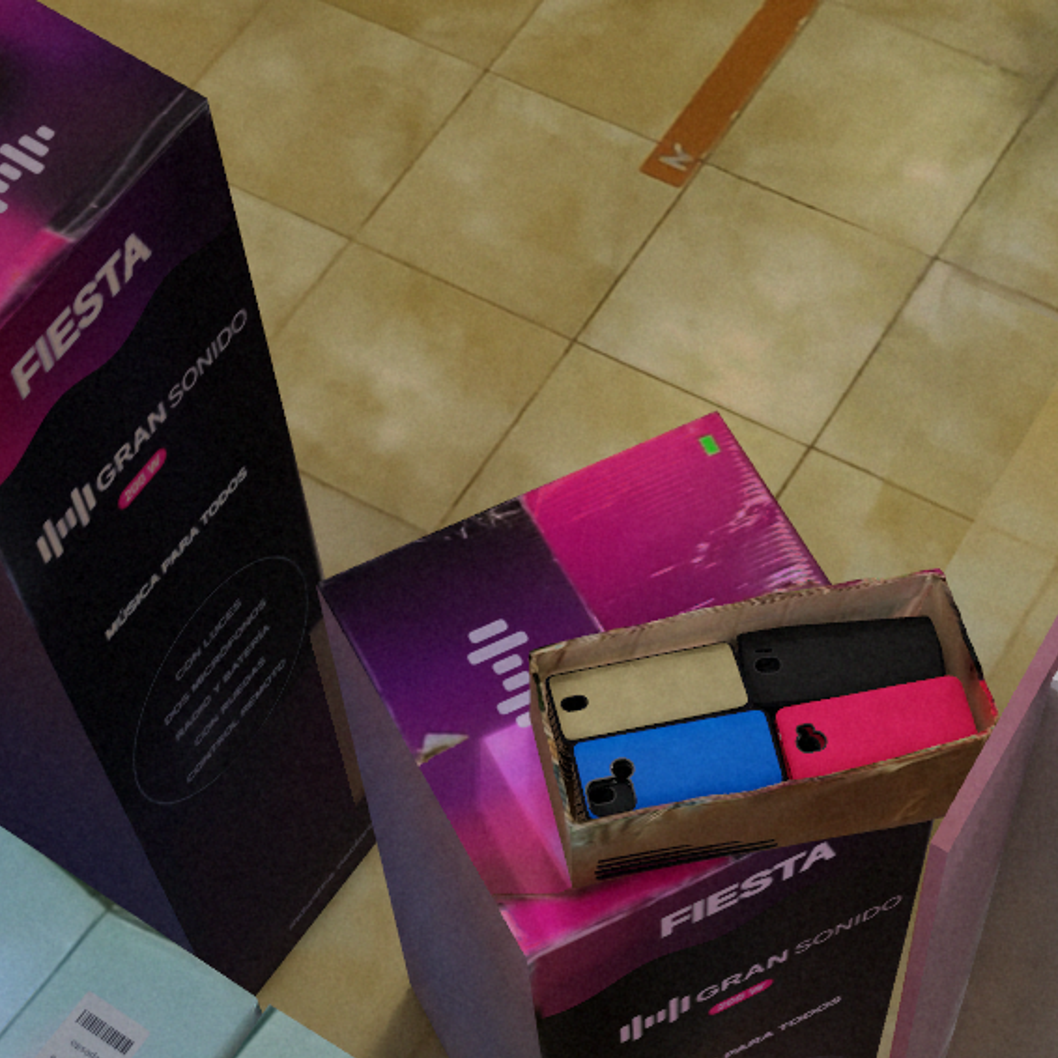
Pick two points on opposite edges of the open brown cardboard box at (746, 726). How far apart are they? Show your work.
Physical span ≈ 36.7 cm
Endpoints: (542, 765), (984, 681)
Span in the image = √((984 - 542)² + (765 - 681)²) = 450 px
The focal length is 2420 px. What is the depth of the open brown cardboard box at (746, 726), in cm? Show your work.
Depth = focal length · physical span / span in the image = 2420 · 36.7 / 450 = 197.4 cm
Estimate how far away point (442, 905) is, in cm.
237.5
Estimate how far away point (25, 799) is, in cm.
266.5
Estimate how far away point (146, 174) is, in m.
1.932
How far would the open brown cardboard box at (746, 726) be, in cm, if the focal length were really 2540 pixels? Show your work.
Depth = focal length · physical span / span in the image = 2540 · 36.7 / 450 = 207.2 cm
